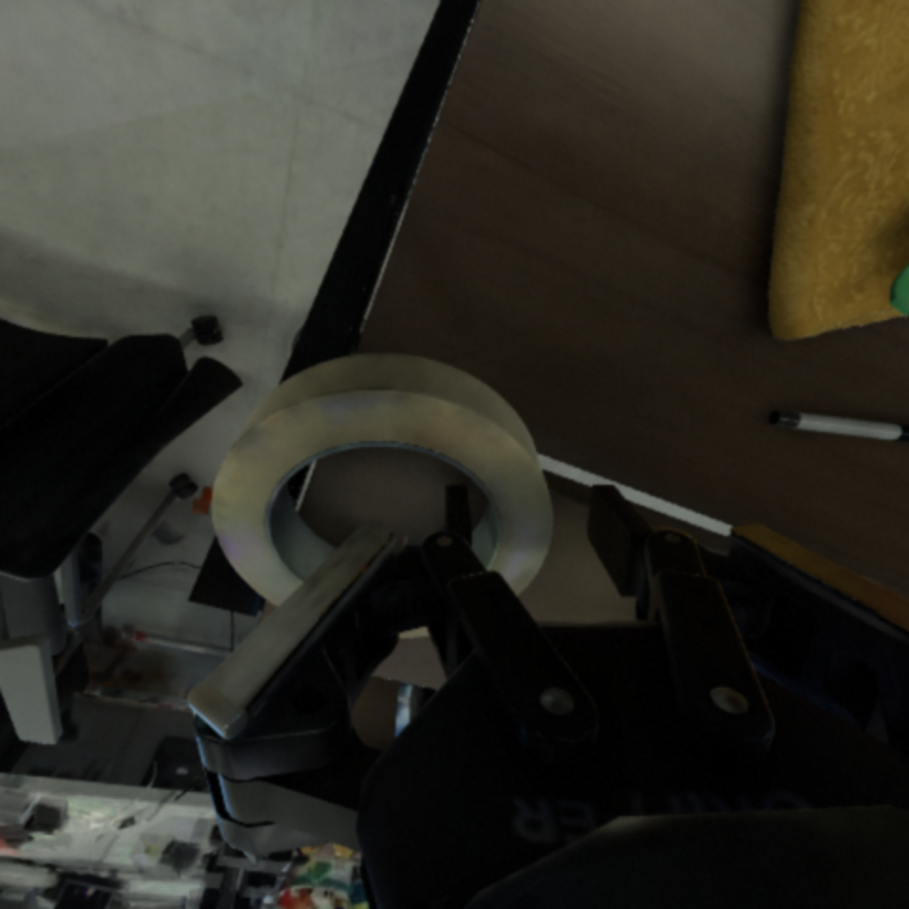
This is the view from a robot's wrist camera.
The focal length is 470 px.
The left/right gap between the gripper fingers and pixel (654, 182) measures 2.9 inches to the right.
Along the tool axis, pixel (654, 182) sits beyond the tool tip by 4.5 inches.
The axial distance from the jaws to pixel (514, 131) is 4.2 inches.
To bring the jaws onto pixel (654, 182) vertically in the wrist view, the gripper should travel 4.9 inches up.
